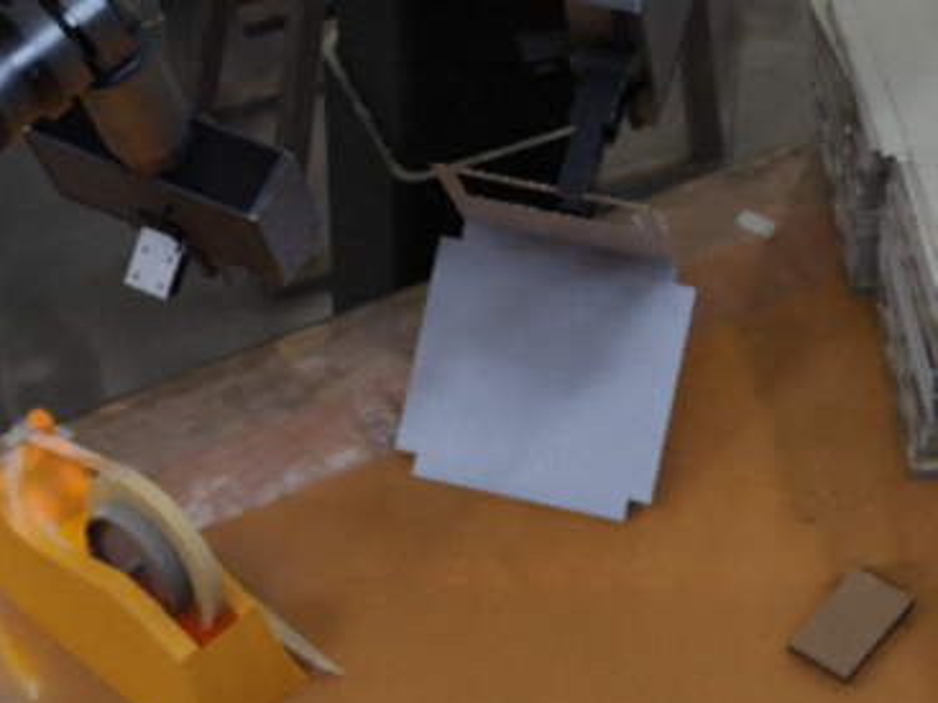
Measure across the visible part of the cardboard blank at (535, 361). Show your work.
Actual size ≈ 17.4 cm
Edge pixels: (508, 495), (565, 215)
Apparent size = √((565 − 508)² + (495 − 215)²) = 286 px
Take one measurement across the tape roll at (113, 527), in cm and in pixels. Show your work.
Actual size ≈ 10.8 cm
Edge pixels: (89, 485), (221, 618)
Apparent size = √((221 − 89)² + (618 − 485)²) = 187 px
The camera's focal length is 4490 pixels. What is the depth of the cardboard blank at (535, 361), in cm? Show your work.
Distance = focal length × actual size ÷ apparent size = 4490 × 17.4 ÷ 286 = 273.2 cm
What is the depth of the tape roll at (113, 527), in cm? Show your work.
Distance = focal length × actual size ÷ apparent size = 4490 × 10.8 ÷ 187 = 259.3 cm
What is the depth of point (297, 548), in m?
2.636
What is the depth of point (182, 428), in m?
2.698
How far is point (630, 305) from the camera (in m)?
2.641
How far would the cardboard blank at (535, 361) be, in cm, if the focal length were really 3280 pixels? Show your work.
Distance = focal length × actual size ÷ apparent size = 3280 × 17.4 ÷ 286 = 199.6 cm
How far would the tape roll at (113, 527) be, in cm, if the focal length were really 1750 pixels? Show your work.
Distance = focal length × actual size ÷ apparent size = 1750 × 10.8 ÷ 187 = 101.1 cm
